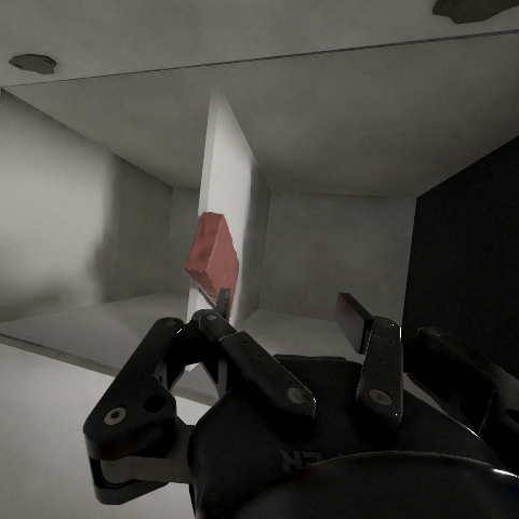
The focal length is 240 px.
Prompt: how much further does the gripper need to advance to be level with pixel (314, 38)
(in mm) Leave out the unit.
Response: 104

Prompt: Find how much pixel (496, 17) is above or below the end effector axis, per the wrist camera. (in mm)
Response: 197 up

Prompt: How far sideways must you move the gripper to be aligned with pixel (496, 17), in mm?
Response: 161 to the right

Prompt: Does pixel (314, 38) appear on the right-hand side relative to the gripper?
Response: yep

Prompt: How far should I advance the hand so its fingertips are level with pixel (496, 17), in mm? Leave out the unit.
Response: 70

